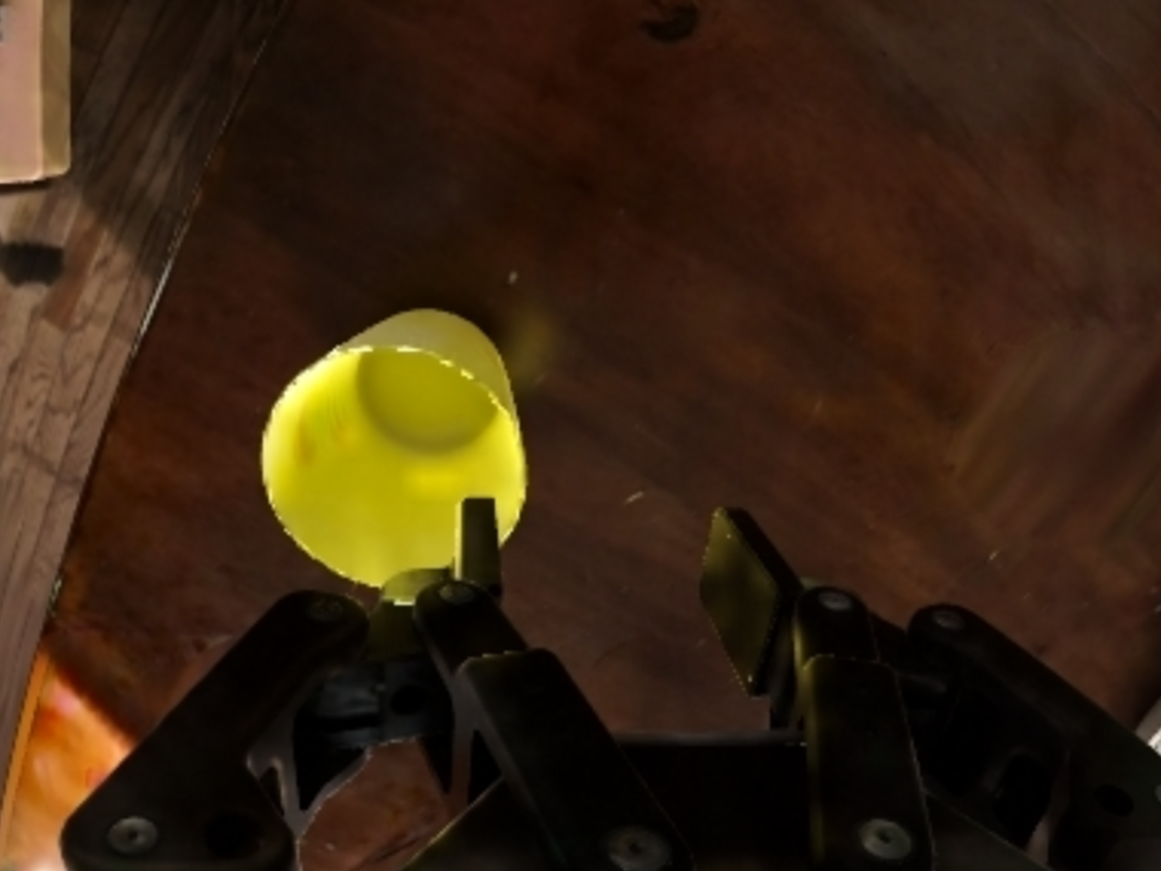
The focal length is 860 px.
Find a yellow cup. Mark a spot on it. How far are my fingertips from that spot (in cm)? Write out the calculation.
Where the fingertips would meet: at (601, 540), depth ~ 17.2 cm
Yellow cup: at (447, 432), depth ~ 32.4 cm
Ahead = object depth - fingertip depth = 32.4 - 17.2 = 15.2 cm
Right of the fingertips ~ -3.4 cm
Down from the fingertips ~ -3.6 cm
Straight-line distance = sqrt(ahead**2 + right**2 + down**2) = sqrt(15.2**2 + (-3.4)**2 + (-3.6)**2) = 16.0 cm
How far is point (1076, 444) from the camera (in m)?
0.298
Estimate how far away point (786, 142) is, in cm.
26.2
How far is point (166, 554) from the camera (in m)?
0.367
